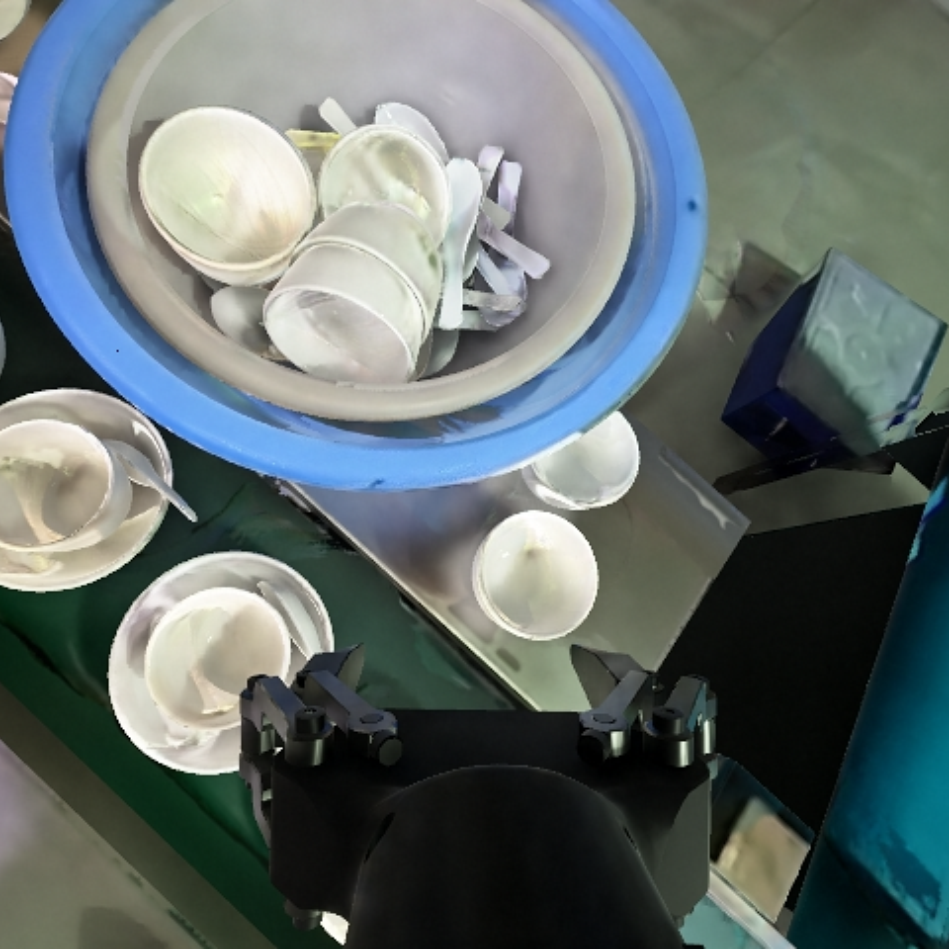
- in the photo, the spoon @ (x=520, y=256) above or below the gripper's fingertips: Above.
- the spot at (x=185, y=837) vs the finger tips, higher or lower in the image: Lower.
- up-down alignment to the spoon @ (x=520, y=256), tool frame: 21.7 centimetres up.
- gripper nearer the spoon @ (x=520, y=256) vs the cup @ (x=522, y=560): The cup.
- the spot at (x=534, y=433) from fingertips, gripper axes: 3.4 centimetres to the right, 9.5 centimetres up, 2.5 centimetres forward.
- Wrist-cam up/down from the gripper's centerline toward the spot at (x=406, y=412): Up.
